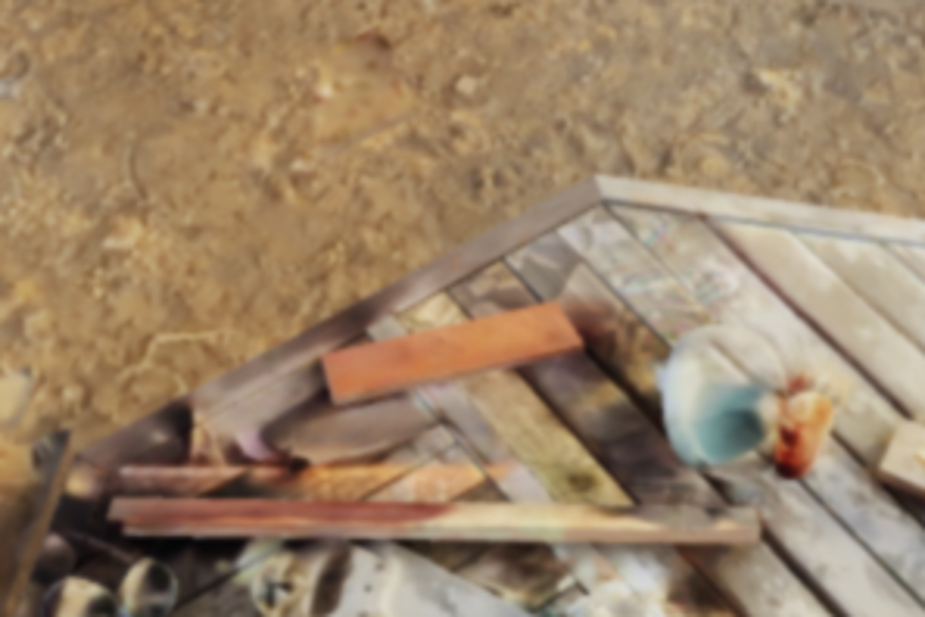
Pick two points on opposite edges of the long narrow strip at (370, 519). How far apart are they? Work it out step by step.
Real size: about 59.3 cm
Edges: (106, 516), (759, 525)
Apparent size = sqrt((759 - 106)^2 + (525 - 516)^2) = 653 px
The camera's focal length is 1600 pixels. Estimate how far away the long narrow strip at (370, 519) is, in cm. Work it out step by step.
Distance from the camera = focal length * real size / apparent size = 1600 * 59.3 / 653 = 145.3 cm
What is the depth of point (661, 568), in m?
1.483
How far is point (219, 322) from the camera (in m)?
2.428
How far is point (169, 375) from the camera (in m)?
2.364
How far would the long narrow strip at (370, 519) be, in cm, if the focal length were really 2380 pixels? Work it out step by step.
Distance from the camera = focal length * real size / apparent size = 2380 * 59.3 / 653 = 216.1 cm
